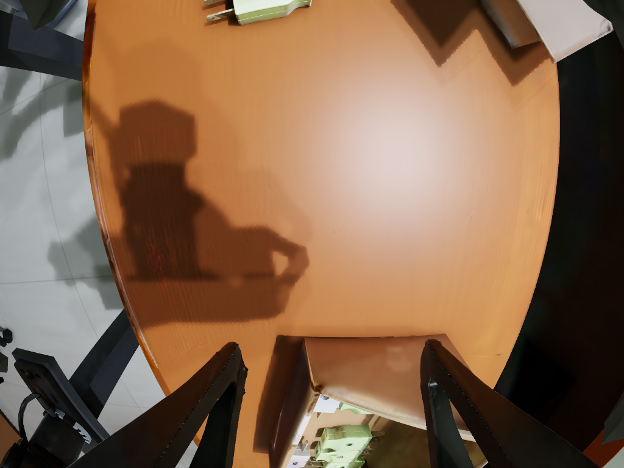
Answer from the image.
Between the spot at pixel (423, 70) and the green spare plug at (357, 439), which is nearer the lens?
the spot at pixel (423, 70)
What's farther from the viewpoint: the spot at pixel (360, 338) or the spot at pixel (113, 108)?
the spot at pixel (360, 338)
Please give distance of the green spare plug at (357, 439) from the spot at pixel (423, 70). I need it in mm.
~301 mm
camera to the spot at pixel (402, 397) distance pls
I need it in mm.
~144 mm
